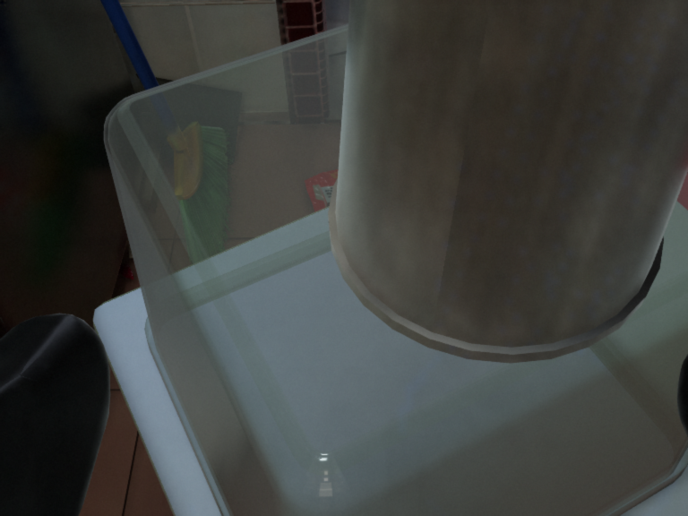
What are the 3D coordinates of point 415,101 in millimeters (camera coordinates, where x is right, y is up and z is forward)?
(13, 29, 138)

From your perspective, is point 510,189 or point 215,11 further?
point 215,11

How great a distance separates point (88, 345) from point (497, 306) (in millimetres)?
100

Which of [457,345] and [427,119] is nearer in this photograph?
[427,119]

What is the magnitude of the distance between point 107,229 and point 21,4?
383mm

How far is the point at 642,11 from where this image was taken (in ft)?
0.372

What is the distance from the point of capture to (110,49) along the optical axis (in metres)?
1.221

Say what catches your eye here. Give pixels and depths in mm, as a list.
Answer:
- green broom (122,29): 1006 mm

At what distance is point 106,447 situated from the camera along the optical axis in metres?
1.118

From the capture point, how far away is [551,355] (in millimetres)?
178

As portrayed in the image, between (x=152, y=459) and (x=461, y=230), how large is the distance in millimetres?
217

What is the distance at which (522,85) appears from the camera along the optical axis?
12.4cm

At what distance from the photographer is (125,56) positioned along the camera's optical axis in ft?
4.588

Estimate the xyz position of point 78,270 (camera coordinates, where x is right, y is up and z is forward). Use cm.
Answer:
(-38.0, -1.7, 108.0)

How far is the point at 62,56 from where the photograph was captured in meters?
1.019

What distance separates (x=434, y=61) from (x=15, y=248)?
0.877 metres

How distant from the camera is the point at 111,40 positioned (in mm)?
1232

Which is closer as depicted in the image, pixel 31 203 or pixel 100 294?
pixel 31 203
